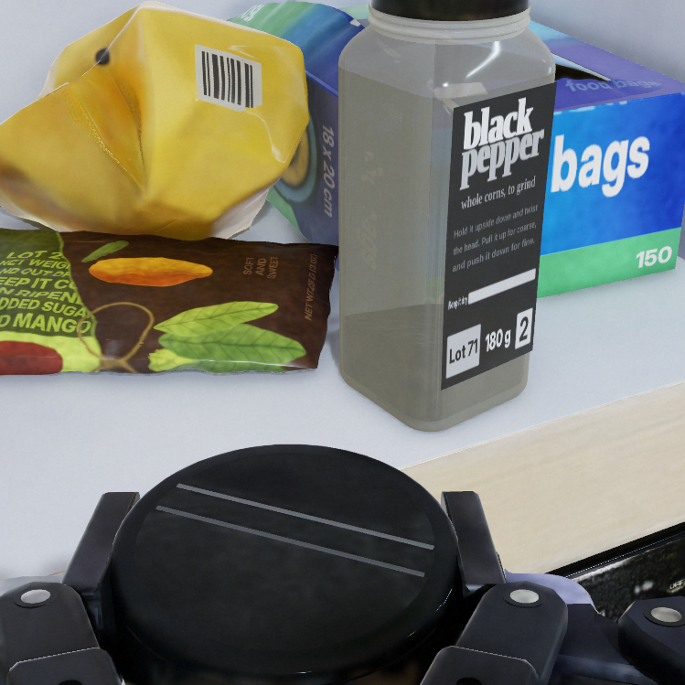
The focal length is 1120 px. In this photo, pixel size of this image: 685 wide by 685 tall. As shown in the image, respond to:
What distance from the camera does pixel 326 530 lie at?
0.177 meters

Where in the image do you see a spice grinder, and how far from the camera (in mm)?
[457, 273], 342 mm

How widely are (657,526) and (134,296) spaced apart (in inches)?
8.52

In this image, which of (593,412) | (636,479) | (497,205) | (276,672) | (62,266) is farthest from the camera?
(62,266)

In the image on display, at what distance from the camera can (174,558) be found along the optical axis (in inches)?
6.73

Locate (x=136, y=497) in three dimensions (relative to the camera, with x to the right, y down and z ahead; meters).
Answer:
(-0.036, 0.027, 0.194)

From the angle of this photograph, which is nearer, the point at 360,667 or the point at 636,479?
the point at 360,667

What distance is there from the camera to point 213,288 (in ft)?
1.378

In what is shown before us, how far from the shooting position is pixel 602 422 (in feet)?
1.272

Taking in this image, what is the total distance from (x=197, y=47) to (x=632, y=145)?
172mm

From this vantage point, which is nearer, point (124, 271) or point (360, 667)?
point (360, 667)

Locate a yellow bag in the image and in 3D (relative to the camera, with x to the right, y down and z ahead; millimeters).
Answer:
(182, 154), at (-61, -72, 424)

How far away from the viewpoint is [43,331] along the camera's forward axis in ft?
1.321

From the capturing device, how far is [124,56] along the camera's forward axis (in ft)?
1.424

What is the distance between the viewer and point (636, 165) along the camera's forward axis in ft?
1.444

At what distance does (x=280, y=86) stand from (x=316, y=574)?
0.303 m

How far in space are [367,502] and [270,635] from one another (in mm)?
33

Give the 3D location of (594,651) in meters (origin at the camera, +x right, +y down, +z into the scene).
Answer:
(0.034, 0.041, 0.152)

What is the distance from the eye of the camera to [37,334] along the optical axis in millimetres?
402
